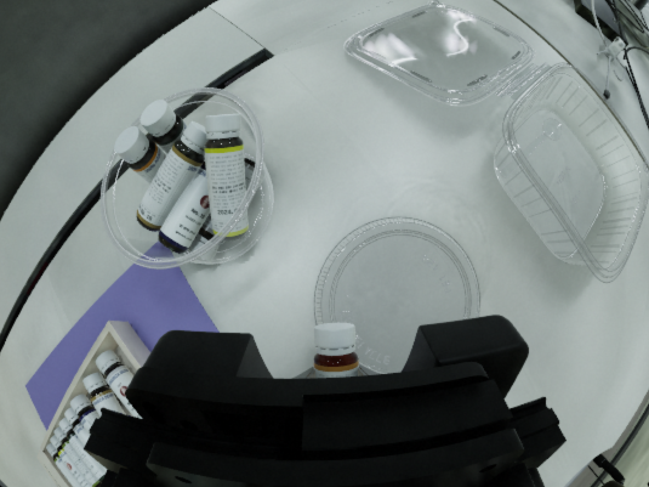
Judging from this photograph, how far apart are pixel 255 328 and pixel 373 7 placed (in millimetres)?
357

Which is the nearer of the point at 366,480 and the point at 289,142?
the point at 366,480

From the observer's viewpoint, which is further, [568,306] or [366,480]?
[568,306]

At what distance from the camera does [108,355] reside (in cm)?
17.9

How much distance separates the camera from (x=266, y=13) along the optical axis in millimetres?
257

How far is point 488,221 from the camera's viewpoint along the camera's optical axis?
7.99 inches

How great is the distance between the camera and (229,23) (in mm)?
257

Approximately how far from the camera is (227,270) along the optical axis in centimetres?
20.6

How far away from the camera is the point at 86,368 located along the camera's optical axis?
0.170 metres

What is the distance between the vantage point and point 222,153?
14.9 cm

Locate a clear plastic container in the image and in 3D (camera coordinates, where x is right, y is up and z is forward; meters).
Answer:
[597,191], at (0.289, 0.054, 0.201)

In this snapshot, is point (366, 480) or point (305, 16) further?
point (305, 16)

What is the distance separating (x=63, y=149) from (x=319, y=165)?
1.098 feet

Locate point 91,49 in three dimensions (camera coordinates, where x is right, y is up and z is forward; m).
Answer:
(-0.306, 0.251, 0.222)

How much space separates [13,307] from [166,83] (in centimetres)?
36.1

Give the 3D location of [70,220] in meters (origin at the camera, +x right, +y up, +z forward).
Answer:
(-0.281, 0.024, 0.228)

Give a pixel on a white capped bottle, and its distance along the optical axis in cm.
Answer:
(152, 158), 15.8 cm

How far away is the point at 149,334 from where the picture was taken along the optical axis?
19.9 centimetres

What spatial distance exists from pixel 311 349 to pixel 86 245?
24.1cm
